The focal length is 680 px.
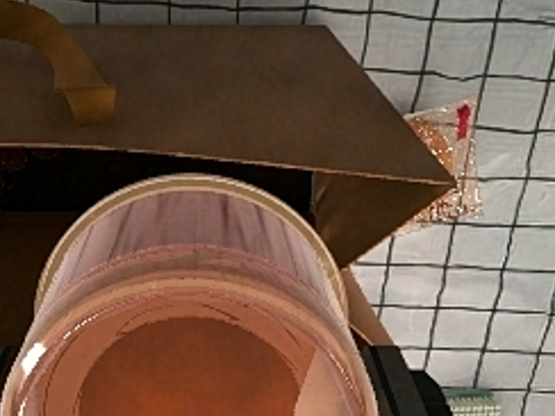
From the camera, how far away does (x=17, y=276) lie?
39.6 cm

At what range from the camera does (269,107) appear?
0.304m

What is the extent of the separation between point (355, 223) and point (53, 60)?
0.571 ft

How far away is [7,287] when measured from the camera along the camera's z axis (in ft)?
1.257

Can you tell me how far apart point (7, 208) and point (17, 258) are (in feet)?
0.387

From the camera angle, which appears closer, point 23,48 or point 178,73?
point 178,73

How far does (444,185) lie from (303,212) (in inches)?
11.68

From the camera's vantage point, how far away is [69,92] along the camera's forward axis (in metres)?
0.245

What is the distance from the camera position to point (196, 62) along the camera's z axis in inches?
14.99

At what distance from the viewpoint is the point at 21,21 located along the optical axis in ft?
1.168

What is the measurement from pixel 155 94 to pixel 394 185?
0.113 metres

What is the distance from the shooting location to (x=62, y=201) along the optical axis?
20.54 inches

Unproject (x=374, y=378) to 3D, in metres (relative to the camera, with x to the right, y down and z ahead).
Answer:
(0.020, 0.035, 0.141)

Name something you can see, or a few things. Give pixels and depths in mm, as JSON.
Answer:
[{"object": "clear round container", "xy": [185, 214], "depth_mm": 150}]

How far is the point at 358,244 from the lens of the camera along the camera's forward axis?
0.851 ft

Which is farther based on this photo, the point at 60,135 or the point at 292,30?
the point at 292,30

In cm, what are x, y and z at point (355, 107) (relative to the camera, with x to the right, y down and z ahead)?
(3.4, -4.4, 31.8)

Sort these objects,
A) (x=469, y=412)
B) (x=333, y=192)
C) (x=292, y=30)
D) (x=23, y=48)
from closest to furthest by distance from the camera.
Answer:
(x=333, y=192), (x=23, y=48), (x=292, y=30), (x=469, y=412)
